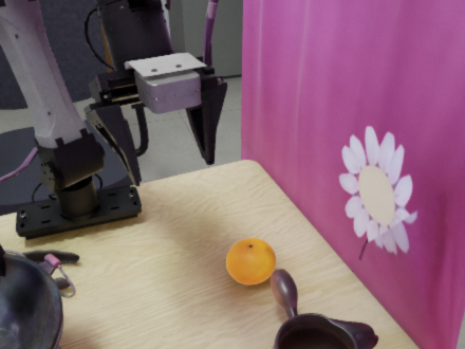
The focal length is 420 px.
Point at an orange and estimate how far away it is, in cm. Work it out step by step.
Position in the image: (249, 268)
Edge pixels: (226, 261), (275, 261)
Size in the image = 275 - 226 = 49 px
Physical size ~ 7.4 cm
Depth = focal length * physical size / size in the image = 420 * 7.4 / 49 = 63.4 cm
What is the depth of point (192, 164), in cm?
223.2
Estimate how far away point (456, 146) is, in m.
0.414
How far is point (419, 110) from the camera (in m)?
0.454
